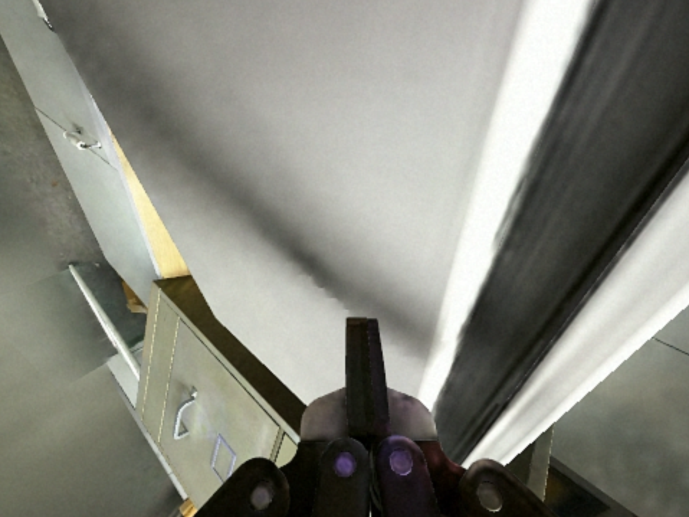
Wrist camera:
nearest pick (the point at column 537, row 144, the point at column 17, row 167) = the point at column 537, row 144
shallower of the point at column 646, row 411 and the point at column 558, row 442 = the point at column 646, row 411
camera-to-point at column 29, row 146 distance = 108.1 cm
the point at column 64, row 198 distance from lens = 122.0 cm
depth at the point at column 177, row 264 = 72.1 cm
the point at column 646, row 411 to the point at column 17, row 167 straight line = 202.1 cm
